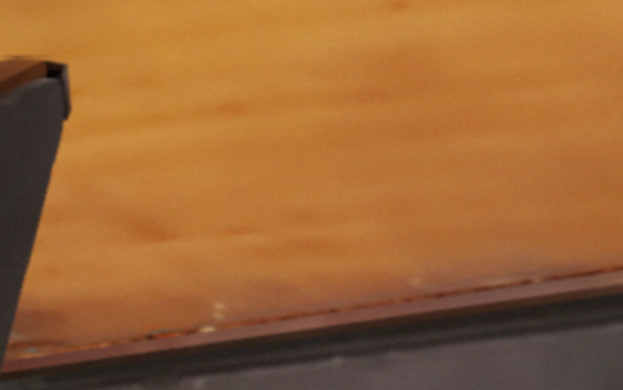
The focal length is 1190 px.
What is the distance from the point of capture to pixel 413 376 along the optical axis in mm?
483

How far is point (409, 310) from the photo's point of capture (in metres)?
0.492

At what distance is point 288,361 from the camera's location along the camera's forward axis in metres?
0.507

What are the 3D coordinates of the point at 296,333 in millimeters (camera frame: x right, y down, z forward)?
(-6, 59, 507)

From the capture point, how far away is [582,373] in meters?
0.458

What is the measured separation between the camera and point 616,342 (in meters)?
0.460

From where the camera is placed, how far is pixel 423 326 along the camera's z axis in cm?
49.3

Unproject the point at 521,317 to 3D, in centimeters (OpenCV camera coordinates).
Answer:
(8.5, 5.0, 48.0)

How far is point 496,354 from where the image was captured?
1.558 feet

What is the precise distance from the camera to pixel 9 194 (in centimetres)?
9.5

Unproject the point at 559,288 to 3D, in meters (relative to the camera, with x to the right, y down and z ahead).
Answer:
(0.099, 0.037, 0.474)

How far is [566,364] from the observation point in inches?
18.20
